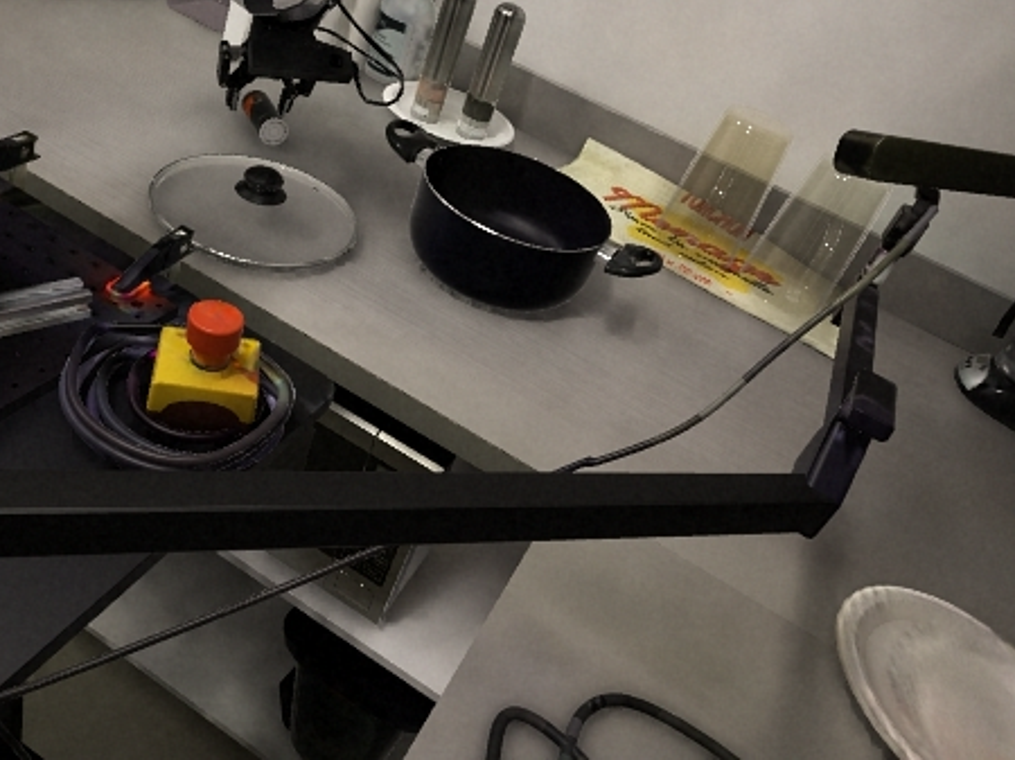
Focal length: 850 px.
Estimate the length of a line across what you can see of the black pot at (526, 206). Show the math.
Actual size ≈ 29.1 cm
Opposite edges: (413, 202), (653, 274)
Apparent size = sqrt((653 - 413)^2 + (274 - 202)^2) = 251 px
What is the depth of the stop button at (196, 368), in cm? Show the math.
Actual size ≈ 7.7 cm
Opposite edges: (156, 361), (259, 380)
Apparent size = sqrt((259 - 156)^2 + (380 - 361)^2) = 105 px
Distance from the camera = focal length * actual size / apparent size = 850 * 7.7 / 105 = 62.3 cm
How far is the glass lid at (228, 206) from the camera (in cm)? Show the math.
Actual size ≈ 24.3 cm
Opposite edges: (149, 187), (355, 238)
Apparent size = sqrt((355 - 149)^2 + (238 - 187)^2) = 212 px
Distance from the camera = focal length * actual size / apparent size = 850 * 24.3 / 212 = 97.4 cm
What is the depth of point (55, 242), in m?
0.779
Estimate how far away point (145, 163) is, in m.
1.037
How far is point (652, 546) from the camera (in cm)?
77.4
